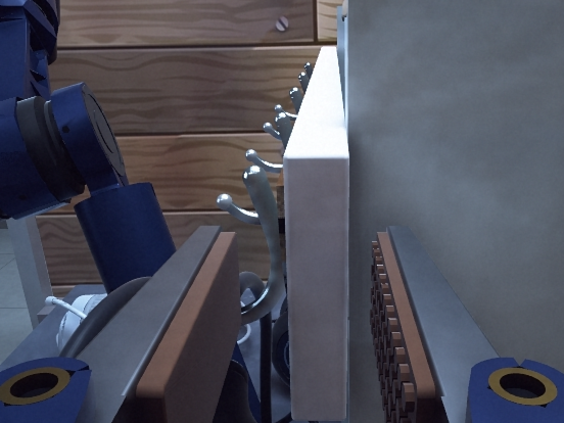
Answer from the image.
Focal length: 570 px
Question: Robot hand: nearer to the spot at pixel [380, 95] or to the spot at pixel [40, 90]? Format: JSON
Answer: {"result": "spot at pixel [380, 95]"}

Question: By how much, and which way, is the spot at pixel [364, 327] off to the side of the gripper? (Unit: centimeters) Format: JSON Count right as positive.
Answer: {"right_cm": 1.4}

Question: fingertips to the spot at pixel [364, 327], forward component along the gripper's axis only? (Unit: centimeters) Format: JSON
Answer: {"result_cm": 3.1}

